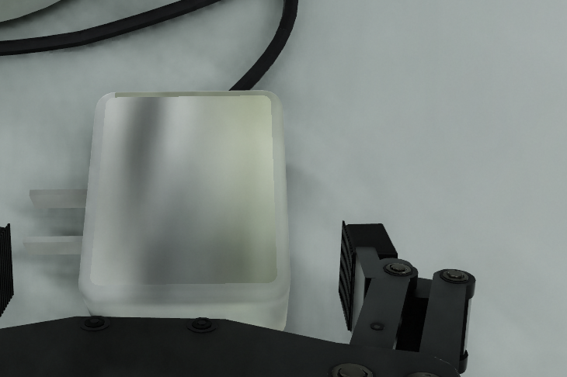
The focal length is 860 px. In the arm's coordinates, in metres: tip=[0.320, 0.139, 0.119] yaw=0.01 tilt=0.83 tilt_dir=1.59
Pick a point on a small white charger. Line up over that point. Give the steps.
Small white charger: at (154, 186)
Spot straight below the gripper: (184, 297)
Error right in the picture: about -0.005 m
Error up in the picture: about 0.014 m
Picture right, in the arm's axes = (cos(yaw), sin(yaw)) = (cos(0.01), sin(0.01)) = (1.000, 0.010)
Picture up, in the arm's axes = (-sin(yaw), cos(yaw)) = (-0.010, 1.000)
Move = error right * picture right + error up * picture up = -0.005 * (1.000, 0.010) + 0.014 * (-0.010, 1.000) = (-0.005, 0.014) m
Goal = tip + move = (0.320, 0.139) + (-0.005, 0.014) = (0.315, 0.153) m
Length of the move = sqrt((-0.005)^2 + 0.014^2) = 0.015 m
Already lined up (within 0.02 m)? 0.015 < 0.02, so yes
